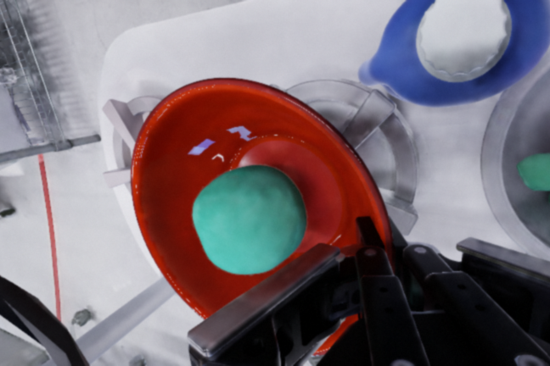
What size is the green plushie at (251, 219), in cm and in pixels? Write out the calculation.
Real span ≈ 6.2 cm
Edge pixels: (199, 241), (302, 198)
Span in the image = √((302 − 199)² + (241 − 198)²) = 112 px
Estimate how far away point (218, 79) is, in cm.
14.1
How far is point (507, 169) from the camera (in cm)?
21.3
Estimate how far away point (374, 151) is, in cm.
21.7
